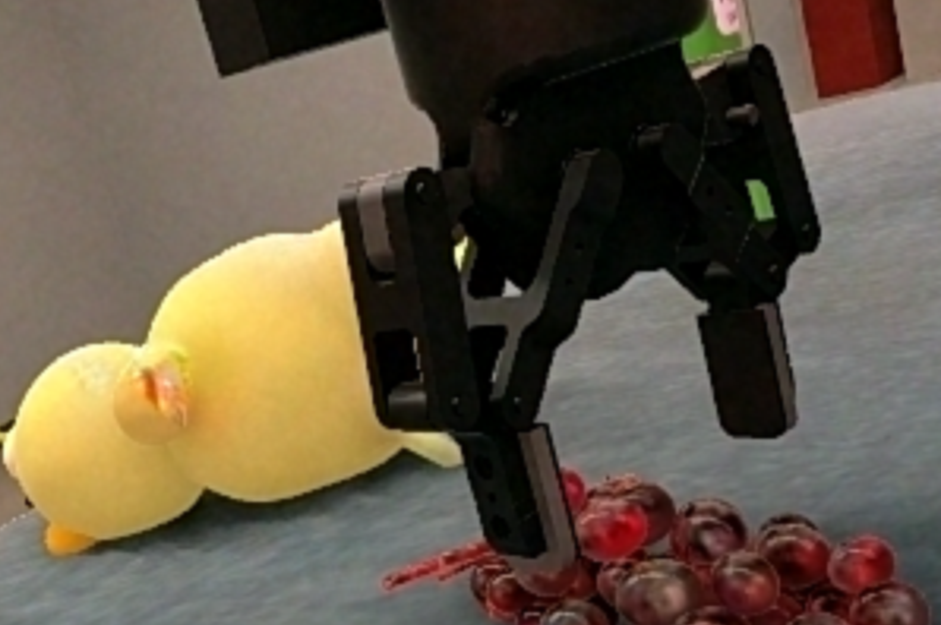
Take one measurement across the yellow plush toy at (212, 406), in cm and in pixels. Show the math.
Physical span ≈ 9.5 cm
Opposite edges: (183, 278), (233, 498)
Apparent span = sqrt((233 - 183)^2 + (498 - 278)^2) = 226 px
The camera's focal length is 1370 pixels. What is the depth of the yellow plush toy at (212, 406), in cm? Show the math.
Distance = focal length * physical span / apparent span = 1370 * 9.5 / 226 = 57.6 cm
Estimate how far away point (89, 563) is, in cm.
58.5
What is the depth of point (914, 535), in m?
0.378
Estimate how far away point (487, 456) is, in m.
0.327
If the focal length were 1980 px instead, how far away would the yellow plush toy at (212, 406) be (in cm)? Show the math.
Distance = focal length * physical span / apparent span = 1980 * 9.5 / 226 = 83.2 cm
